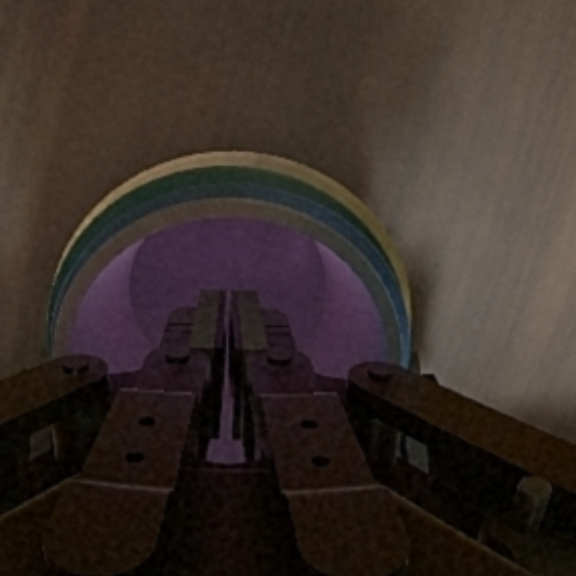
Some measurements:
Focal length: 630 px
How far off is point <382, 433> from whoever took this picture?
112 mm.
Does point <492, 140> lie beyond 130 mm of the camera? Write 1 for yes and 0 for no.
1
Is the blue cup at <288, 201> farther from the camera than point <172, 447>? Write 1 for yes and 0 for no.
1
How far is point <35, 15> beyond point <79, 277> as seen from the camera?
35 mm.
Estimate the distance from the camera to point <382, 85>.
174 mm.
